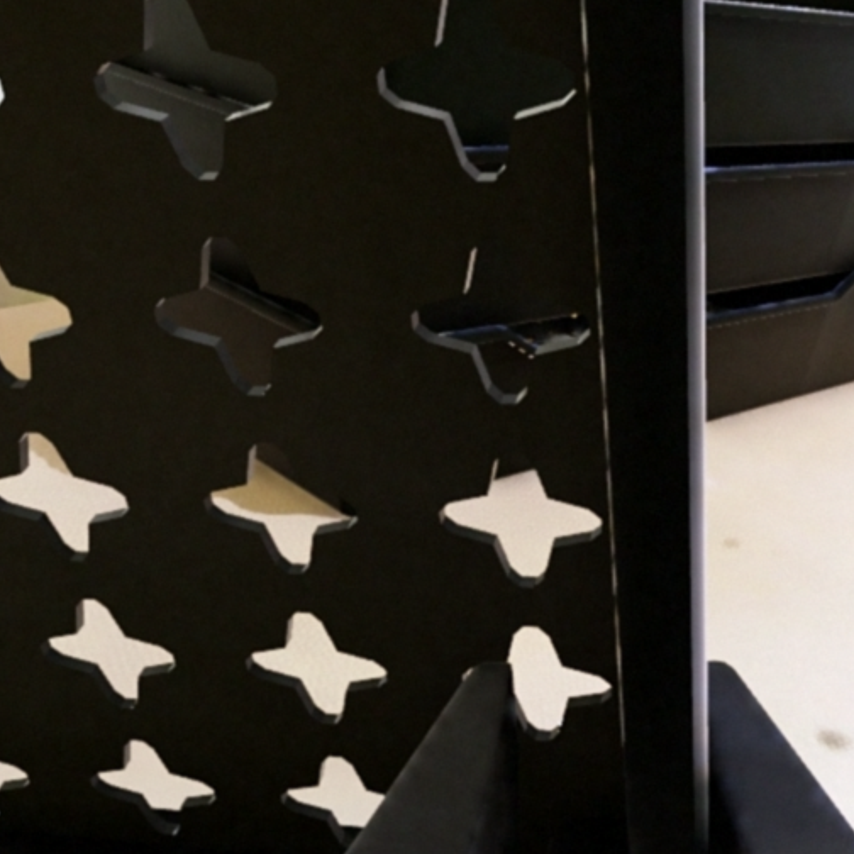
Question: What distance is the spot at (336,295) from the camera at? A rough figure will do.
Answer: Roughly 12 cm

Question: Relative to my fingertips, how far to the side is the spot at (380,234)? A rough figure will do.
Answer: 2 cm left

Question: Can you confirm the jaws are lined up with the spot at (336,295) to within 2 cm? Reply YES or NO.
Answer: NO

